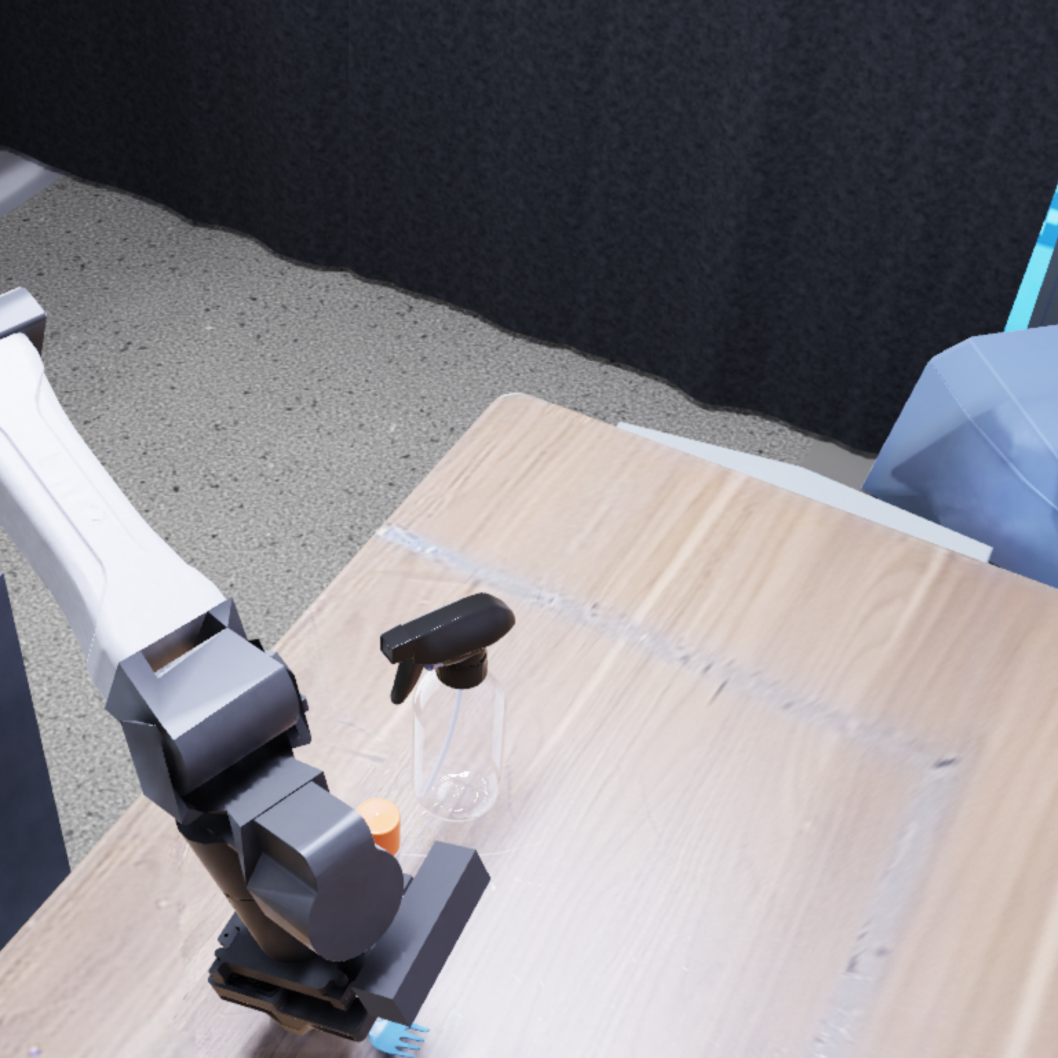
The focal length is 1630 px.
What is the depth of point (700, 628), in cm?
121.6
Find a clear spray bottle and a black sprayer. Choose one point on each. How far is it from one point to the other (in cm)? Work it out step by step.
Clear spray bottle: pixel (451, 792), depth ≈ 104.4 cm
Black sprayer: pixel (451, 655), depth ≈ 96.7 cm
Offset across the image ≈ 9.4 cm
Depth offset = 104.4 - 96.7 = 7.7 cm
Distance = √(offset across the image² + depth offset²) = √(9.4² + 7.7²) = 12.2 cm
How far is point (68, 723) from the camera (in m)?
2.231
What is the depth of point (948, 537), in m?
2.316
